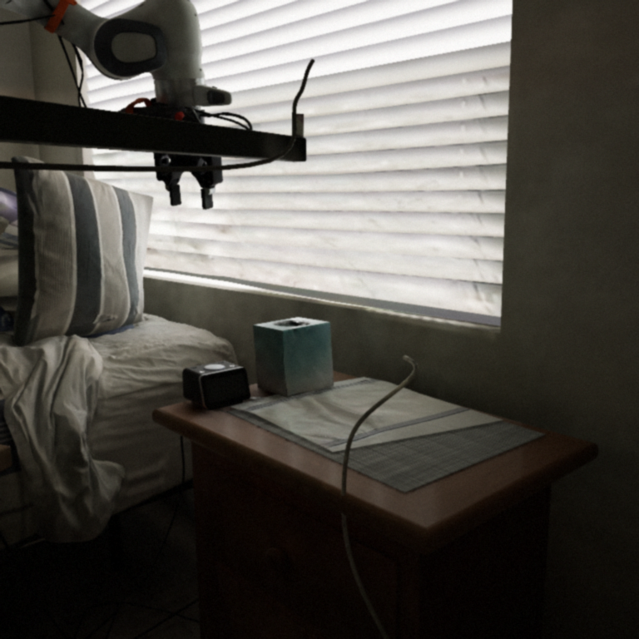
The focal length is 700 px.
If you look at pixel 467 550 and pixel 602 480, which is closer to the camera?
pixel 467 550

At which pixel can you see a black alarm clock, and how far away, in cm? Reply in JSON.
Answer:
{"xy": [220, 379], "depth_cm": 128.4}

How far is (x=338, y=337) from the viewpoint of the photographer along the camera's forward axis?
5.316 feet

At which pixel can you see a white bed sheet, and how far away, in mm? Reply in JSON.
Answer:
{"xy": [54, 413], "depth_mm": 1349}

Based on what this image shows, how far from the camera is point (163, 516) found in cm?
225.1

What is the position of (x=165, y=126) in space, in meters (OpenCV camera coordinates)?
(-0.132, -0.165, 0.597)

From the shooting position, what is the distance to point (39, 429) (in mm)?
1328

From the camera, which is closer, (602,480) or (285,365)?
(602,480)

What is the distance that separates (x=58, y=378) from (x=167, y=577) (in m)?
0.750

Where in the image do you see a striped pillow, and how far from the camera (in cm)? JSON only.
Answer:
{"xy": [89, 256], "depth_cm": 168.5}

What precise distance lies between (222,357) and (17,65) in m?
1.815

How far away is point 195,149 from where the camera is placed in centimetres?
63.8

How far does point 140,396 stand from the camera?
60.94 inches

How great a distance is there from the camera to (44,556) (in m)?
2.010

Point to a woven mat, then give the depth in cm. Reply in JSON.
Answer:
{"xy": [426, 461], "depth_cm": 103.0}

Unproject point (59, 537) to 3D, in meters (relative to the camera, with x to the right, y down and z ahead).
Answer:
(-0.494, 0.413, 1.325)

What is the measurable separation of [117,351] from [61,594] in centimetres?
70.1

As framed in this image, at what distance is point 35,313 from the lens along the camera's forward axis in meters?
1.611

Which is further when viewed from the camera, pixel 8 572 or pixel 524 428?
pixel 8 572

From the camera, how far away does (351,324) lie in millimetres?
1581

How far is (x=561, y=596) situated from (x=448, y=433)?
39.9 centimetres

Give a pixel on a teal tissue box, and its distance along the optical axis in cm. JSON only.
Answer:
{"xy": [294, 369], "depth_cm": 133.7}
